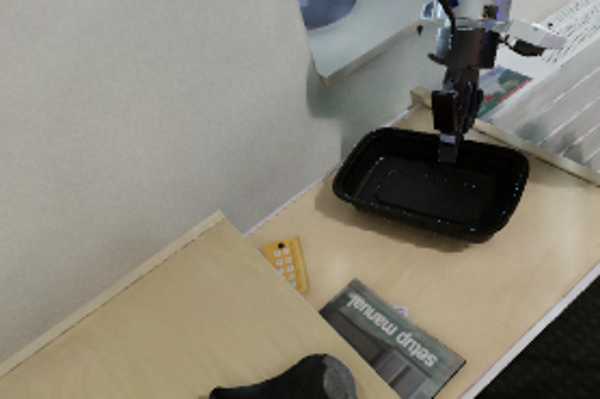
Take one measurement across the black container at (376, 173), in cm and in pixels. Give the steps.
True size ≈ 22.5 cm
Edge pixels: (345, 159), (518, 202)
Apparent size = √((518 - 345)² + (202 - 159)²) = 178 px
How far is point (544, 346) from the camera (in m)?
1.211
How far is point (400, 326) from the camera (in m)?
0.604
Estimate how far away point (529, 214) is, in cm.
66.5
